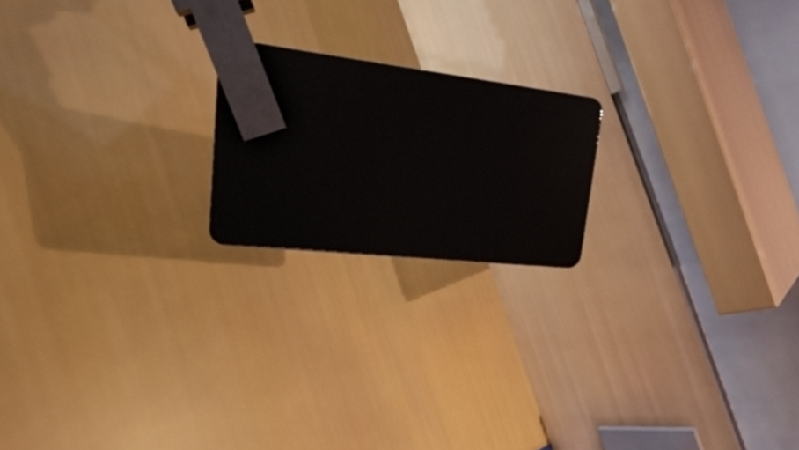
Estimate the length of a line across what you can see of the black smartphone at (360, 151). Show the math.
Actual size ≈ 16.0 cm
Edges: (212, 142), (593, 167)
Size in pixels = √((593 - 212)² + (167 - 142)²) = 382 px
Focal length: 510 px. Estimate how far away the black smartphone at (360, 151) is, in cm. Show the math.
Distance from the camera = focal length · actual size / size in pixels = 510 · 16.0 / 382 = 21.4 cm
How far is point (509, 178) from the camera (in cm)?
22.3
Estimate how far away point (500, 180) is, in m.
0.222
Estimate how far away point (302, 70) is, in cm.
19.6
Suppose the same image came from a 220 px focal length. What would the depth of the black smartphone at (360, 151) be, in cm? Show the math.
Distance from the camera = focal length · actual size / size in pixels = 220 · 16.0 / 382 = 9.2 cm
